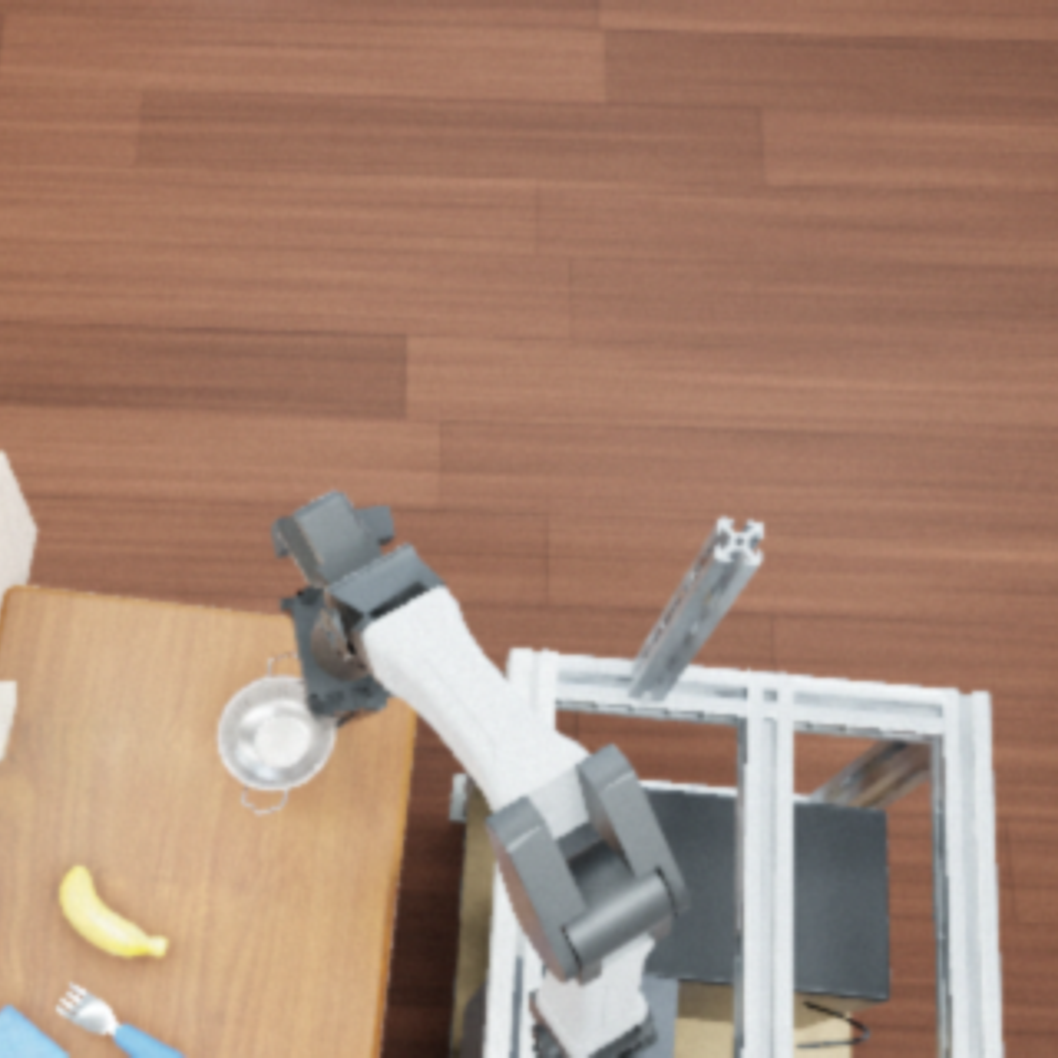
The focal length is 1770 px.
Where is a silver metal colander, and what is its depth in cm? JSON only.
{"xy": [282, 725], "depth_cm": 146.5}
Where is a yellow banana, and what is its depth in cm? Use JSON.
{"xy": [77, 907], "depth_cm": 143.4}
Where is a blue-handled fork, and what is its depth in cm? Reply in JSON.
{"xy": [90, 1016], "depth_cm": 142.9}
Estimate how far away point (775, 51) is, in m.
2.468
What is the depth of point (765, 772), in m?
1.499
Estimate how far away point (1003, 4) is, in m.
2.487
